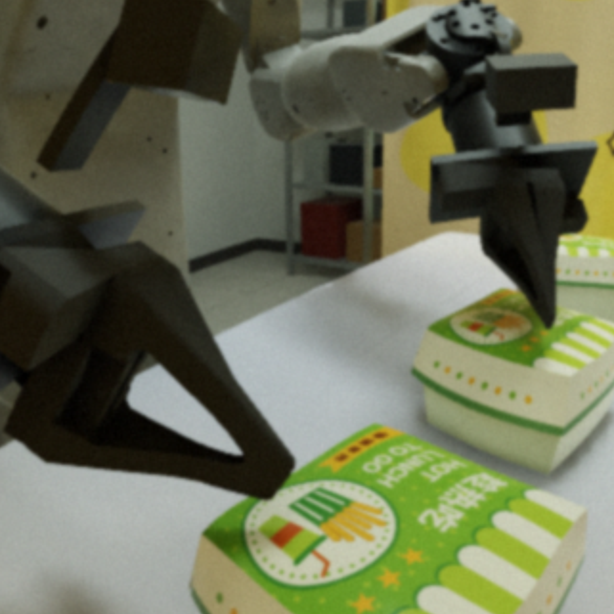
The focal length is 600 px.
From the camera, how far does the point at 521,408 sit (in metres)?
0.320

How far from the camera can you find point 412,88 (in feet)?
1.381

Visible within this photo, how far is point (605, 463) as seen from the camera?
1.082ft

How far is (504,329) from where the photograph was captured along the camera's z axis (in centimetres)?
35.6

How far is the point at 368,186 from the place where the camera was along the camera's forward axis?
111.5 cm

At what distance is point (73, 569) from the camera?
27.1 centimetres

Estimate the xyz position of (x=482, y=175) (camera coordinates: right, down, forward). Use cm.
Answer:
(9.8, -7.7, 32.7)

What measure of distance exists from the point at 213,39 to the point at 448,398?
271 millimetres

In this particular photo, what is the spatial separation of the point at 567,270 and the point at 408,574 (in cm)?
46.5

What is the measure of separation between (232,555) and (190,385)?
61mm

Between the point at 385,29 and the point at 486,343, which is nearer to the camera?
the point at 486,343

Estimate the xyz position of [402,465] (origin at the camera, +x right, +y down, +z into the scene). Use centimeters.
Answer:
(3.6, 6.1, 22.2)

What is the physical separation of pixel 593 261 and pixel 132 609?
1.665ft

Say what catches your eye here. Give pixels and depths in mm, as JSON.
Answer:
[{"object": "green white burger box", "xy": [553, 394], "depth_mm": 308}]

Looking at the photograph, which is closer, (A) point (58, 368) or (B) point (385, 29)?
(A) point (58, 368)

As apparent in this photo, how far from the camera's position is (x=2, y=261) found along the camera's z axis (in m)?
0.128

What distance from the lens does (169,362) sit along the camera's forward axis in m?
0.164

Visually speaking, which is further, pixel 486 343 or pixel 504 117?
pixel 486 343
